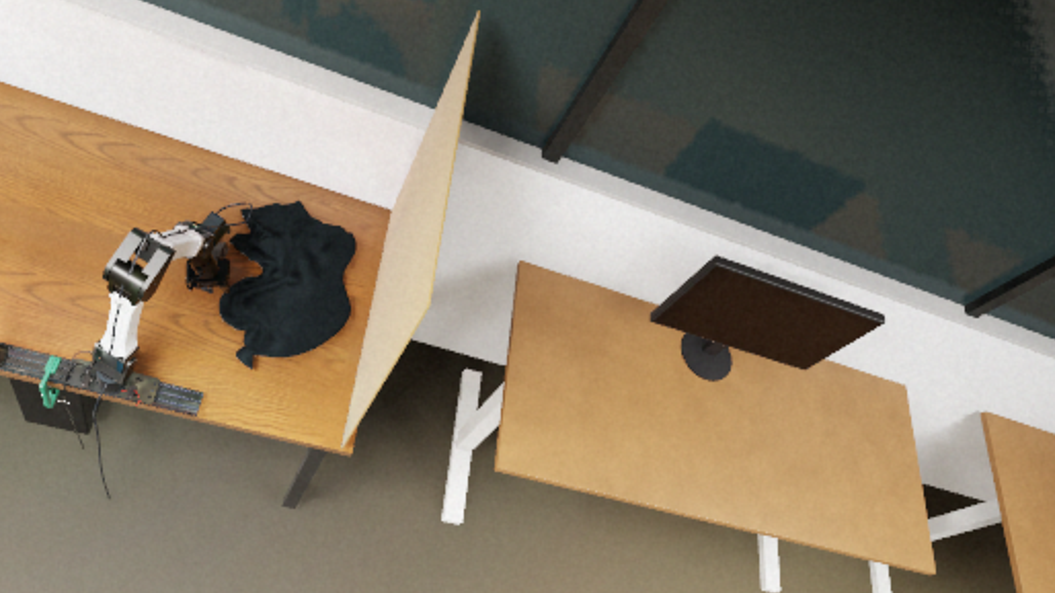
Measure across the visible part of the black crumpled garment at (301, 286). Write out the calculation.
Physical size ≈ 29.5 cm
Endpoints: (236, 281), (346, 291)
Apparent size = √((346 - 236)² + (291 - 281)²) = 110 px
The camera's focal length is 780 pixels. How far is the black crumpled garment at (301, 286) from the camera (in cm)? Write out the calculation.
Depth = focal length · physical size / apparent size = 780 · 29.5 / 110 = 209.2 cm
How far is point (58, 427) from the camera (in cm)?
249.4
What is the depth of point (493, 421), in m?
2.706
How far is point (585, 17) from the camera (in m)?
1.841
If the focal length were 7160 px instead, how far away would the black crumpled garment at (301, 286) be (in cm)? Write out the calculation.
Depth = focal length · physical size / apparent size = 7160 · 29.5 / 110 = 1920.2 cm
